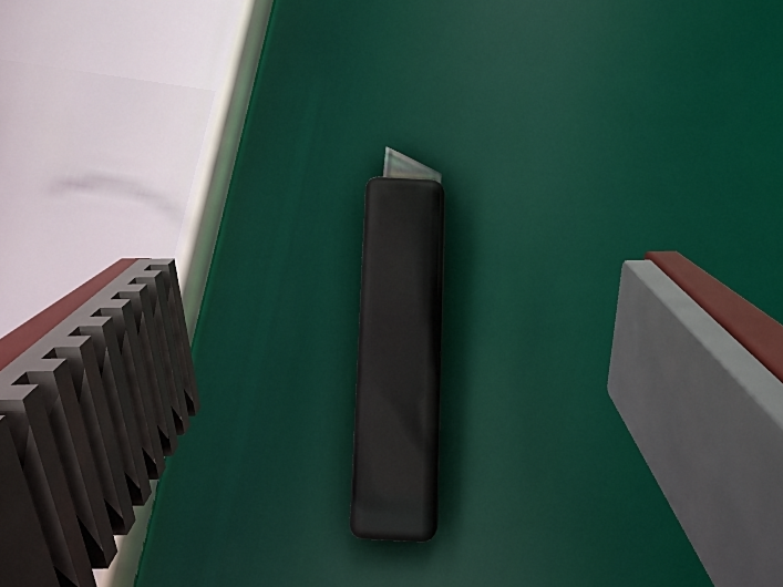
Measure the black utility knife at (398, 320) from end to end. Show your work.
Actual size ≈ 11.0 cm
Edges: (393, 540), (403, 154)
Size in pixels = √((403 - 393)² + (540 - 154)²) = 386 px
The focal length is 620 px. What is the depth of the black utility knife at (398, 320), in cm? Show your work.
Depth = focal length × actual size / size in pixels = 620 × 11.0 / 386 = 17.7 cm
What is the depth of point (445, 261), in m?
0.19
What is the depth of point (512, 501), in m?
0.17
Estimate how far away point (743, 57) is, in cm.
20.2
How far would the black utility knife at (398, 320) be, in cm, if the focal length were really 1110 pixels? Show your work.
Depth = focal length × actual size / size in pixels = 1110 × 11.0 / 386 = 31.6 cm
